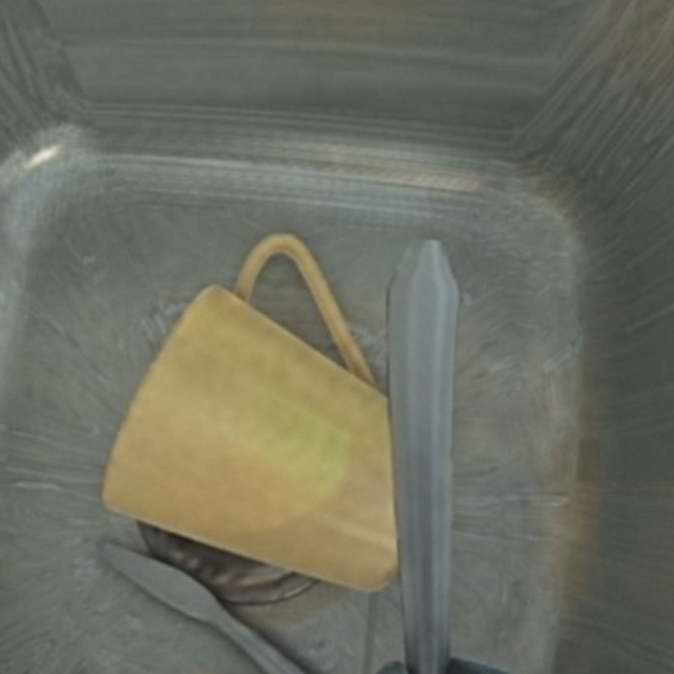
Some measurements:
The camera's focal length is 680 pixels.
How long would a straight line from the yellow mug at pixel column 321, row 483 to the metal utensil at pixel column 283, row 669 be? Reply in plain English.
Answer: The estimated distance from the metal utensil at pixel column 283, row 669 to the yellow mug at pixel column 321, row 483 is 0.122 metres.
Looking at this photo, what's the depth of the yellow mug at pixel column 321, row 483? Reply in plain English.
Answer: The range from the camera to the yellow mug at pixel column 321, row 483 is 0.247 metres.
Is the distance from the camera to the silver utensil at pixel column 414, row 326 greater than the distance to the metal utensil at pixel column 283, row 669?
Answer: no
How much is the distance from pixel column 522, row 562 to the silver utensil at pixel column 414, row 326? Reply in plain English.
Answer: Pixel column 522, row 562 and the silver utensil at pixel column 414, row 326 are 0.221 metres apart.
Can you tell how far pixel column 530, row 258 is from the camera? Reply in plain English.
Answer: In camera coordinates, pixel column 530, row 258 has a depth of 0.349 metres.
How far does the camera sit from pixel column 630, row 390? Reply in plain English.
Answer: Looking through the camera, pixel column 630, row 390 is about 0.288 metres away.
